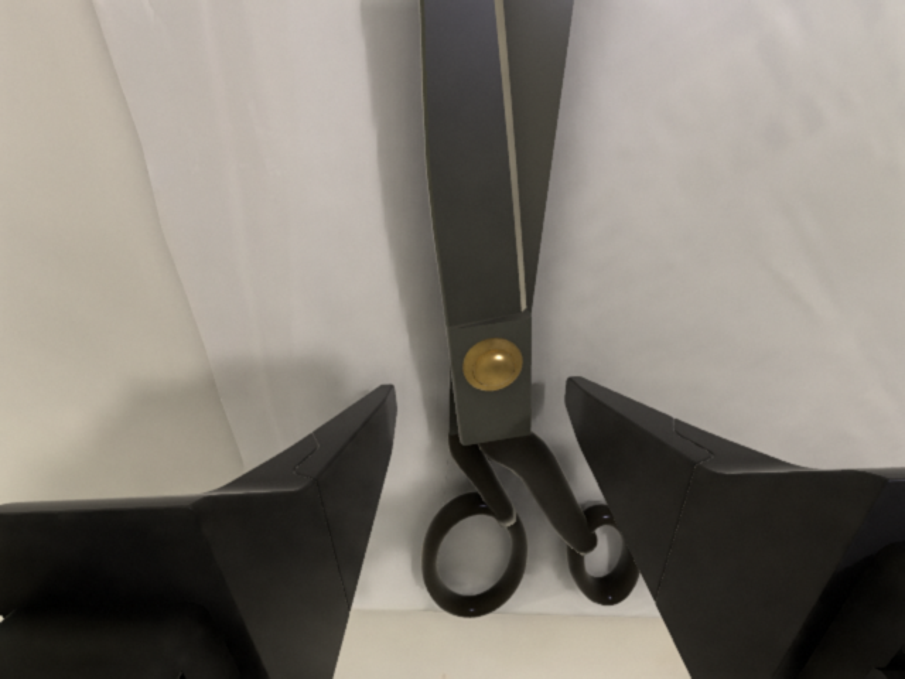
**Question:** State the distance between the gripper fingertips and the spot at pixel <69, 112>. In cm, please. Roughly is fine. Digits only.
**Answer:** 14

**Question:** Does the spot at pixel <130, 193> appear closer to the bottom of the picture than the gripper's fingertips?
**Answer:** no

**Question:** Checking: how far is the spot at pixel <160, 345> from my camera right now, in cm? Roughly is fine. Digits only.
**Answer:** 12

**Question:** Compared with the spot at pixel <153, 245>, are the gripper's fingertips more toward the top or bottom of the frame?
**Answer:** bottom

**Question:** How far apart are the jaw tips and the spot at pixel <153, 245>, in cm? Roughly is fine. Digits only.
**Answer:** 11

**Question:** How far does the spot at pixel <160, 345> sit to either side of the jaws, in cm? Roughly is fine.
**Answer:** left: 11

